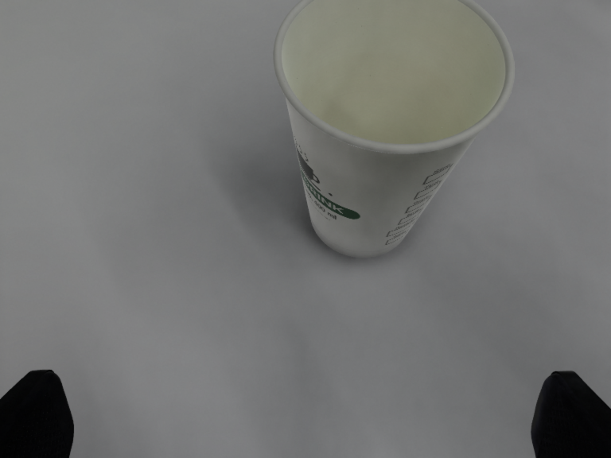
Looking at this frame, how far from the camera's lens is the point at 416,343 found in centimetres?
25.5

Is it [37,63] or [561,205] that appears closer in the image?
[561,205]

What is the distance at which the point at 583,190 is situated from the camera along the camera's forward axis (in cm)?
29.8

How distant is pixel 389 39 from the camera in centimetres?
22.8

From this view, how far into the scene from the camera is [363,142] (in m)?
0.167

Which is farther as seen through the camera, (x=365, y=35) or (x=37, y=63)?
(x=37, y=63)

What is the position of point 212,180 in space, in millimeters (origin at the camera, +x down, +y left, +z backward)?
(-28, 54, -299)

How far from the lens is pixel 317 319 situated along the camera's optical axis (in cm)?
26.1

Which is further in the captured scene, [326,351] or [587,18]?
[587,18]

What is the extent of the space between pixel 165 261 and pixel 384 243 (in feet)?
0.380

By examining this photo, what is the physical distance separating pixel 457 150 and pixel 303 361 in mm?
127

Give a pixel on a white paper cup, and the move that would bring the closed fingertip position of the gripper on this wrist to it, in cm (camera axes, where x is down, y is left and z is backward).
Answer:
[419, 64], offset (-11.1, -5.3, -12.0)

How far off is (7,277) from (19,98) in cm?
12.5

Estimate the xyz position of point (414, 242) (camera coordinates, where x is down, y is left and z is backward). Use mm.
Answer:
(8, -60, -281)

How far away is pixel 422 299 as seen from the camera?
0.873 ft

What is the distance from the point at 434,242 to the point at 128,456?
184 mm

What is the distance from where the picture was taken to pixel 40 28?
14.03 inches

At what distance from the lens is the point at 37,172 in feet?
0.987
